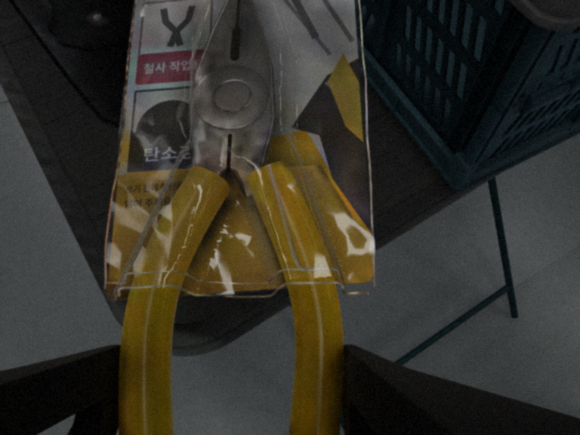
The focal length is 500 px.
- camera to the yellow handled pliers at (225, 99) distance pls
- 5.0 inches.
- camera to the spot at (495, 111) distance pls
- 9.2 inches.
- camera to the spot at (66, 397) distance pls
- 3.5 inches.
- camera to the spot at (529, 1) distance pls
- 7.3 inches.
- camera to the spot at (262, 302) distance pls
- 10.2 inches.
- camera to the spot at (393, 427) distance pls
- 2.7 inches.
